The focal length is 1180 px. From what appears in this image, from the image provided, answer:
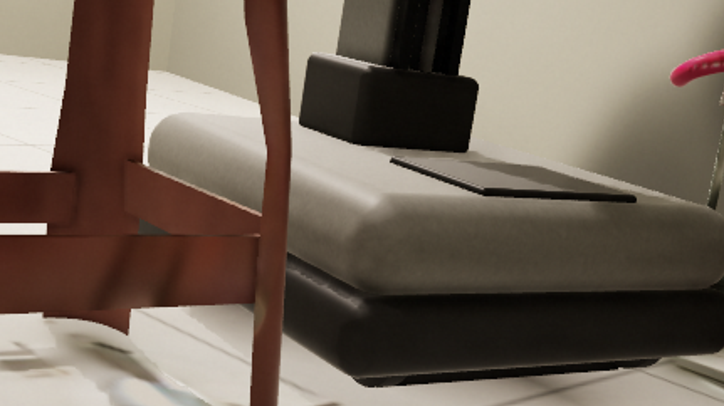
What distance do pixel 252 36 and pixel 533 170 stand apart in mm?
486

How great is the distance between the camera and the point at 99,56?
104.7 centimetres

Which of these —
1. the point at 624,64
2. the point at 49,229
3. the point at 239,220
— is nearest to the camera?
the point at 239,220

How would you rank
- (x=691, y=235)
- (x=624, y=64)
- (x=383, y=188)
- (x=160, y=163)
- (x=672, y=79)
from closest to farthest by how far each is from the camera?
1. (x=383, y=188)
2. (x=691, y=235)
3. (x=160, y=163)
4. (x=672, y=79)
5. (x=624, y=64)

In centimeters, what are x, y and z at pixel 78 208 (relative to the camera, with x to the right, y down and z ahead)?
(-26.1, 0.6, 108.9)

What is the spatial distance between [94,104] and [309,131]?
0.301 meters

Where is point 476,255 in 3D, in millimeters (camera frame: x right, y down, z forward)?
(97, 45, 999)

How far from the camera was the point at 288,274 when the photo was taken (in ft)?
3.412

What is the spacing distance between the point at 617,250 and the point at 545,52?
4.215 ft

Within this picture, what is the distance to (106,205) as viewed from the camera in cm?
108.7

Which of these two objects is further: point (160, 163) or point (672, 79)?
point (672, 79)

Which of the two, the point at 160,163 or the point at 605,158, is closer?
the point at 160,163

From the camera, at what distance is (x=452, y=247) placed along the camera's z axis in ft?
3.226

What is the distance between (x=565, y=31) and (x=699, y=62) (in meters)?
0.915

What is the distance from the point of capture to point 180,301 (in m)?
0.809

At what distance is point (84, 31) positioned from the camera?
1.036 m

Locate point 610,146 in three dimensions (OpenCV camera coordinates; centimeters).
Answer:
(46.1, -10.4, 217.2)

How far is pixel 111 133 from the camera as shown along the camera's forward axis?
3.502ft

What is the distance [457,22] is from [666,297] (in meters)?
0.372

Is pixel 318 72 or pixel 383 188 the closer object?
pixel 383 188

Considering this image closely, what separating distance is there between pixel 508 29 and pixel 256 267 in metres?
1.671

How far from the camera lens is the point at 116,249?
77.4 centimetres

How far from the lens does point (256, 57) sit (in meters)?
0.816
